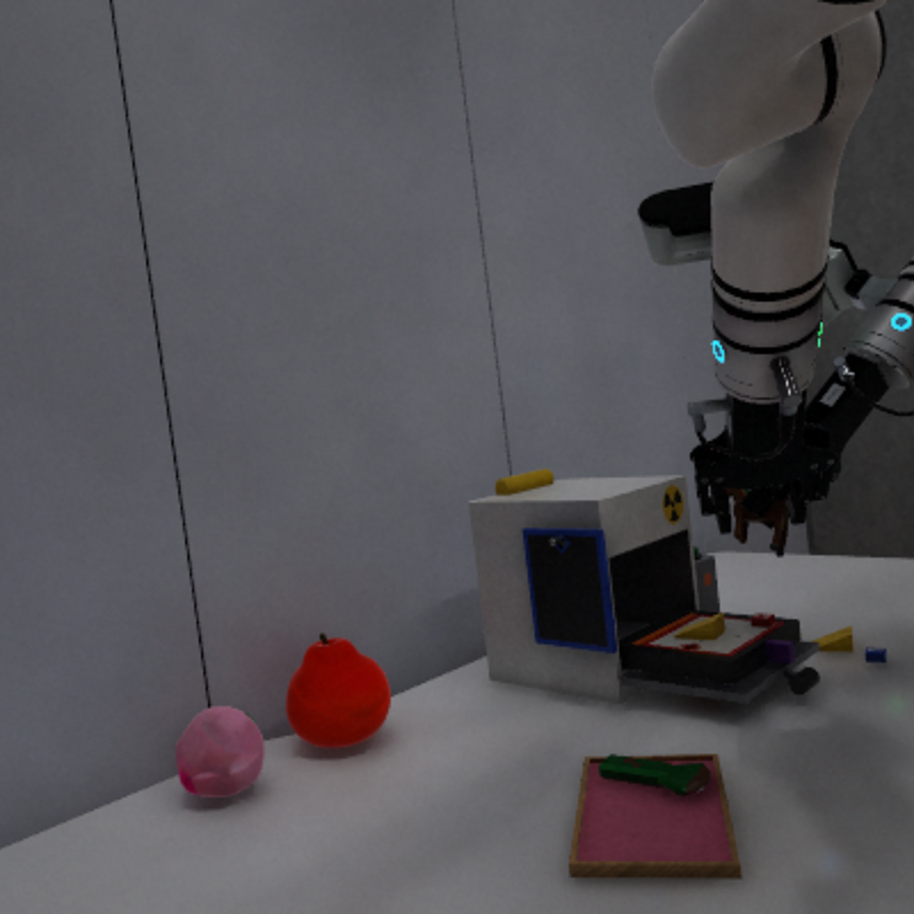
### Give me the width of the red fruit at (x=339, y=677), please.
8 centimeters.

### width of the pink fruit at (x=213, y=752)?
6 centimeters.

### Looking at this photo, is the blue-framed rectangular panel at (x=583, y=595) or the green toy at (x=700, y=775) farther from where the picture was taken?
The blue-framed rectangular panel.

### Which sits closer to the camera, the red-bordered white panel at (x=748, y=634) or the pink fruit at (x=213, y=752), in this frame?
The pink fruit.

### Estimate, in the real 3D scene, the distance from the blue-framed rectangular panel at (x=583, y=595) to the red fruit at (x=339, y=677).
21 centimeters.

